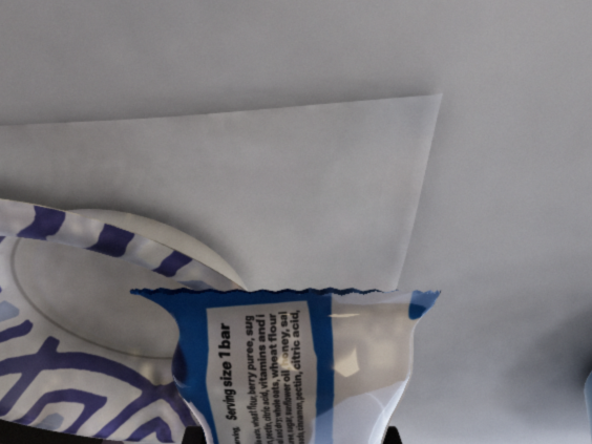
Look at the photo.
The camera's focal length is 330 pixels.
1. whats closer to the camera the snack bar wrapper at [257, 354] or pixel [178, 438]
snack bar wrapper at [257, 354]
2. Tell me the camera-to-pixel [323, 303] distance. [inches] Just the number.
2.2
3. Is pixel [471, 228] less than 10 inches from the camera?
yes
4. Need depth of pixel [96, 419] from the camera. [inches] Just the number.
6.1
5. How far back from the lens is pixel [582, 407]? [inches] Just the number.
8.2
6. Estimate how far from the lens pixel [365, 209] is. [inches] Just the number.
4.4
